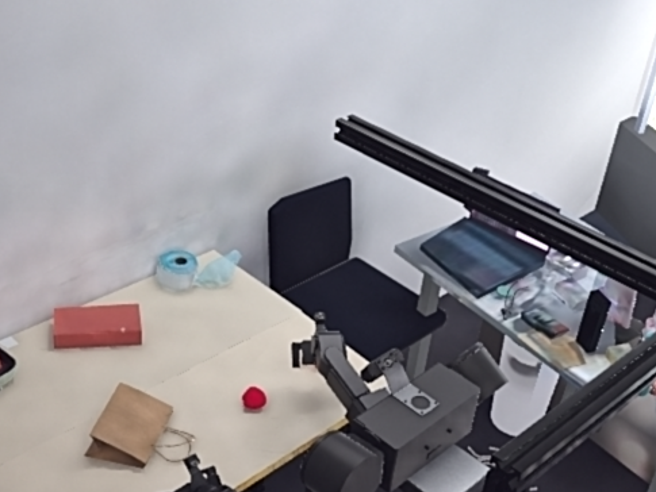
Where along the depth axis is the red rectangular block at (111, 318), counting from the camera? 2.82 meters
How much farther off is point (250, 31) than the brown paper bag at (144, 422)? 0.39 meters
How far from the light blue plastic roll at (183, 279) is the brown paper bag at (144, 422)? 0.59 meters
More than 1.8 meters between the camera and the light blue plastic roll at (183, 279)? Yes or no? Yes
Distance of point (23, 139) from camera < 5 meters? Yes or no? Yes
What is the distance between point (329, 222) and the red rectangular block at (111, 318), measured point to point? 1.00 meters
